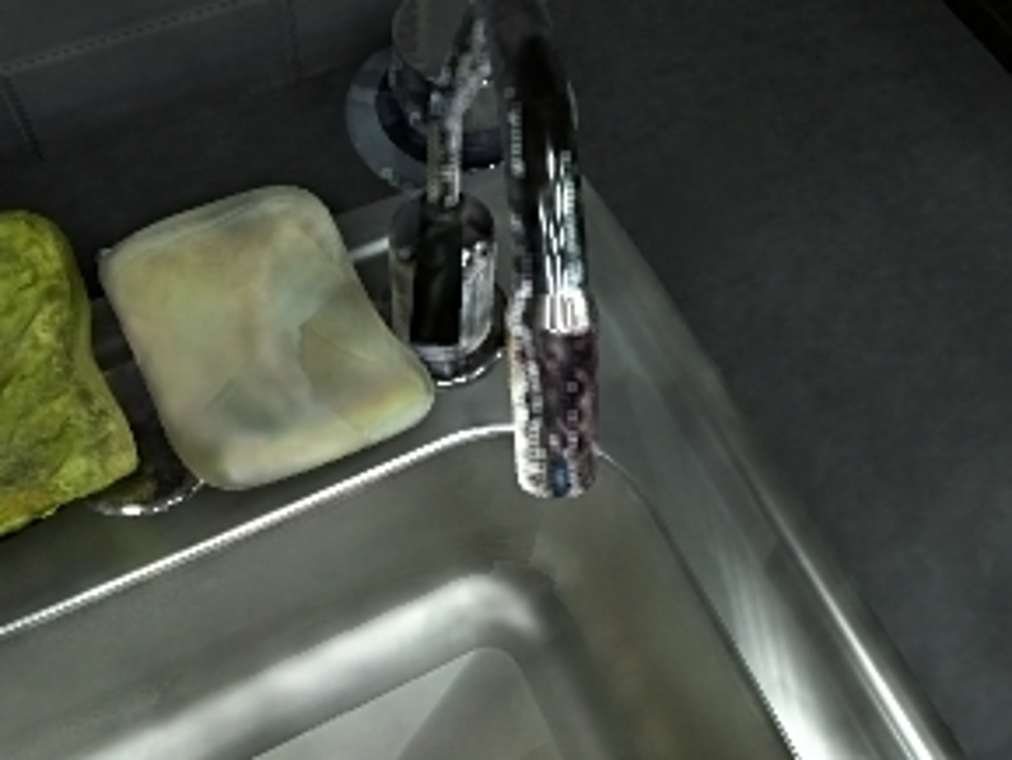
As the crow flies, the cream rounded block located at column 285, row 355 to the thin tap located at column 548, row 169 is 21.5cm.
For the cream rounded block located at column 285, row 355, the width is 7.2cm.
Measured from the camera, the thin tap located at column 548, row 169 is 12.6cm away.
